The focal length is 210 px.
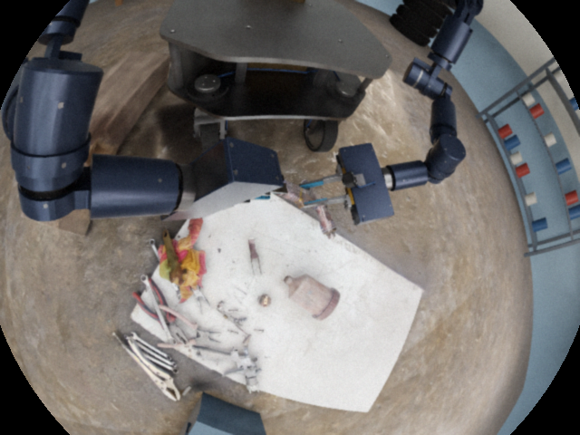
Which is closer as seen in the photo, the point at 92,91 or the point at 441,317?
the point at 92,91

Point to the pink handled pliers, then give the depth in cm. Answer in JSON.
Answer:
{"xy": [189, 323], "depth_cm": 45.1}

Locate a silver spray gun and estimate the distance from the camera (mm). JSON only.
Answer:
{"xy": [250, 366], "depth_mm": 463}

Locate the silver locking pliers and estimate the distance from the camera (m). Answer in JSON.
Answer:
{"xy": [133, 351], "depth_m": 0.388}

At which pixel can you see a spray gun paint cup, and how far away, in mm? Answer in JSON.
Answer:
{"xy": [304, 298], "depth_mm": 492}

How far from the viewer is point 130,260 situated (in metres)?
0.465

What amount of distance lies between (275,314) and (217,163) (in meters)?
0.475

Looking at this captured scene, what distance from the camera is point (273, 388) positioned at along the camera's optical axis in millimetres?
471

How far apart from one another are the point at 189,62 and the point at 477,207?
160.1 cm

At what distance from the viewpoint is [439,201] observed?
2.830 ft

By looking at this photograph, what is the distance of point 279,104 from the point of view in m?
0.415

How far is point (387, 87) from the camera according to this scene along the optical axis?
1016mm

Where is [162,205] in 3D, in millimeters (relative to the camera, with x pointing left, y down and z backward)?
(117, -11, -171)

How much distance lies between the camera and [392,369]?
0.579 m

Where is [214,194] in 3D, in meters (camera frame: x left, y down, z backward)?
(0.072, -0.022, -0.192)

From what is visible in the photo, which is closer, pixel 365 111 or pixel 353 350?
pixel 353 350

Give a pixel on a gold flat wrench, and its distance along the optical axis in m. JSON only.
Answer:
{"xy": [174, 264], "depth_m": 0.466}

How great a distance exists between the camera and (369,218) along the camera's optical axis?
382 millimetres

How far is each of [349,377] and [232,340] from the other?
39.5 cm

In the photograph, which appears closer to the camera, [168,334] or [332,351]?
[168,334]

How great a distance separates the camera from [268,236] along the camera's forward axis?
0.590 meters

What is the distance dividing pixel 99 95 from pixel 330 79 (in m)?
0.705
